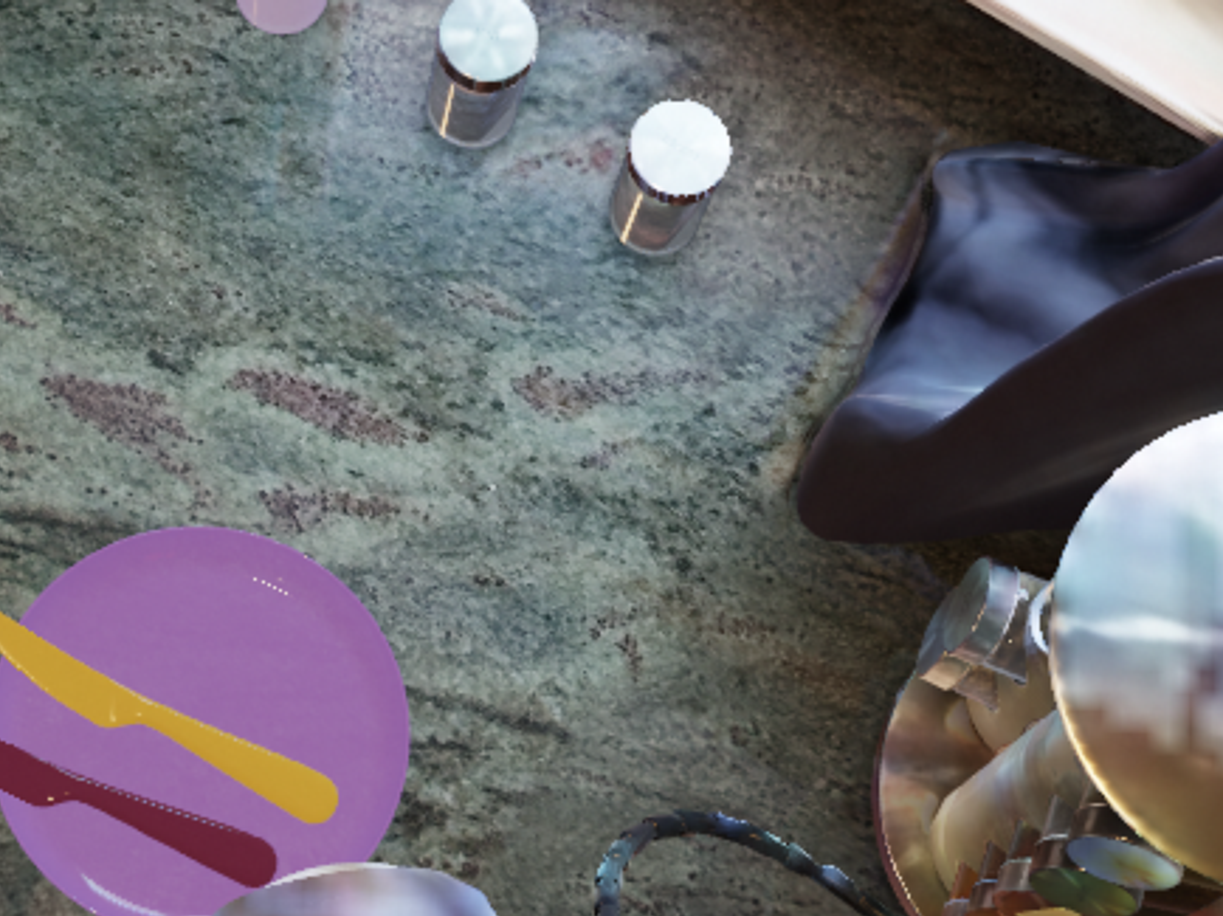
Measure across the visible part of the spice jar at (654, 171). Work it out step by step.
True size ≈ 4.1 cm
Edges: (625, 157), (709, 198)
Apparent size = √((709 - 625)² + (198 - 157)²) = 93 px
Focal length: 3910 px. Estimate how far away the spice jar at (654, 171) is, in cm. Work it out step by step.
Distance from the camera = focal length × true size / apparent size = 3910 × 4.1 / 93 = 172.4 cm
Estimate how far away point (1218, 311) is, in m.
1.55
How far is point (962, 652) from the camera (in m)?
1.63
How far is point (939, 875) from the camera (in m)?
1.72
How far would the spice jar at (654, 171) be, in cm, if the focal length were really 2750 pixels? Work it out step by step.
Distance from the camera = focal length × true size / apparent size = 2750 × 4.1 / 93 = 121.2 cm
